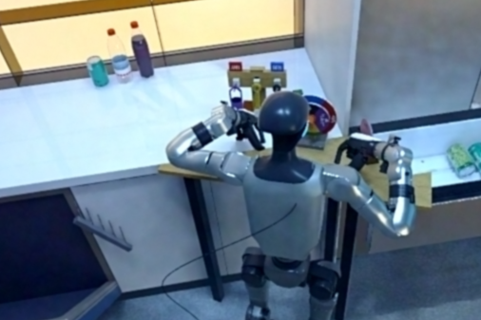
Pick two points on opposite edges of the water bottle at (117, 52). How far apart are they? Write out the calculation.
Real span ≈ 22.5 cm
Edge pixels: (110, 28), (126, 83)
Span in pixels = √((126 − 110)² + (83 − 28)²) = 57 px
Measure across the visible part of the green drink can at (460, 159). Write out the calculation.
Real span ≈ 12.7 cm
Edge pixels: (452, 145), (469, 174)
Span in pixels = √((469 − 452)² + (174 − 145)²) = 34 px
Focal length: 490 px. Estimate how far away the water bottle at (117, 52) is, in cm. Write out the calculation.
Distance from the camera = focal length × real span ÷ span in pixels = 490 × 22.5 ÷ 57 = 193.4 cm
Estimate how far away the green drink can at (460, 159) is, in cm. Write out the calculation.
Distance from the camera = focal length × real span ÷ span in pixels = 490 × 12.7 ÷ 34 = 183.0 cm
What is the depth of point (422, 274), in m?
2.269
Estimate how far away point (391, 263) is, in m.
2.322
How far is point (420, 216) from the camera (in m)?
1.540
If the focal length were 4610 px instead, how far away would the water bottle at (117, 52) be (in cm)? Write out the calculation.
Distance from the camera = focal length × real span ÷ span in pixels = 4610 × 22.5 ÷ 57 = 1819.7 cm
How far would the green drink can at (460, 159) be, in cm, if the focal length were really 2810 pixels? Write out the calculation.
Distance from the camera = focal length × real span ÷ span in pixels = 2810 × 12.7 ÷ 34 = 1049.6 cm
